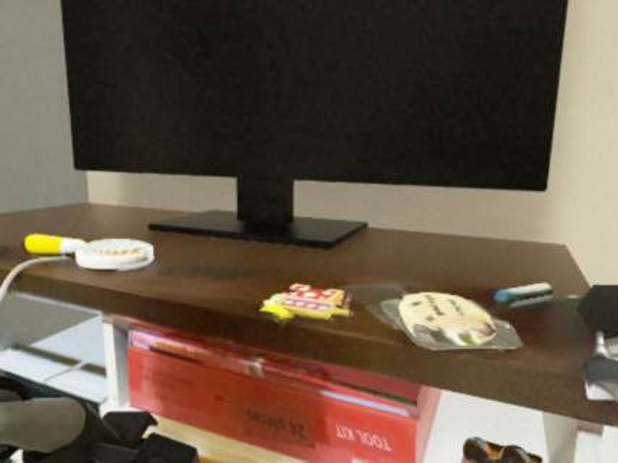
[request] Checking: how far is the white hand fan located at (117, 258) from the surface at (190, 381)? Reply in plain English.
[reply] The distance of the white hand fan located at (117, 258) from the surface at (190, 381) is about 15.3cm.
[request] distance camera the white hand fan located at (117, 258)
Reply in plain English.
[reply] The white hand fan located at (117, 258) sits 48.5cm from the camera.
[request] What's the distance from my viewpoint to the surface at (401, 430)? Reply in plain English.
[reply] The surface at (401, 430) lies at roughly 36.4cm from the camera.
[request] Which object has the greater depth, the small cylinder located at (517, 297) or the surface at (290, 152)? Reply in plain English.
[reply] Between the surface at (290, 152) and the small cylinder located at (517, 297), the one that lies farther from the camera is the surface at (290, 152).
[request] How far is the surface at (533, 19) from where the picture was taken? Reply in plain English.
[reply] The estimated depth of the surface at (533, 19) from the camera is 53.8cm.
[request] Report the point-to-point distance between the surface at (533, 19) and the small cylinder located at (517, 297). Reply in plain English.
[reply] The small cylinder located at (517, 297) lies at a distance from the surface at (533, 19) of about 34.6cm.
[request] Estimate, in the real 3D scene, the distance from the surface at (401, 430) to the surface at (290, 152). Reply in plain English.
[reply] The surface at (401, 430) and the surface at (290, 152) sit about 43.7cm from each other.
